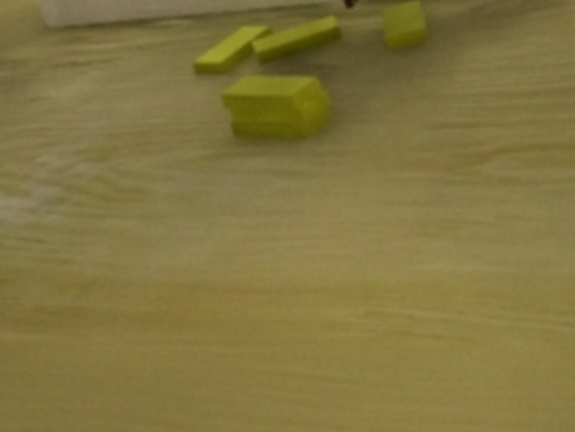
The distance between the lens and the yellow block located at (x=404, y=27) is 0.929 m.
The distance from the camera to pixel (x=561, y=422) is 0.581 m.
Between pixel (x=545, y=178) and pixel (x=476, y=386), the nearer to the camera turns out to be pixel (x=476, y=386).
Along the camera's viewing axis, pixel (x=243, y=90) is 0.870 m out.
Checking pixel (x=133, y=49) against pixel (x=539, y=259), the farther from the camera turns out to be pixel (x=133, y=49).
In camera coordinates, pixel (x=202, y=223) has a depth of 0.804 m.
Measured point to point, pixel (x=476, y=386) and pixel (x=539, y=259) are 0.083 m apart.
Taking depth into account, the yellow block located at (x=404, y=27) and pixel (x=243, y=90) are 0.105 m apart.
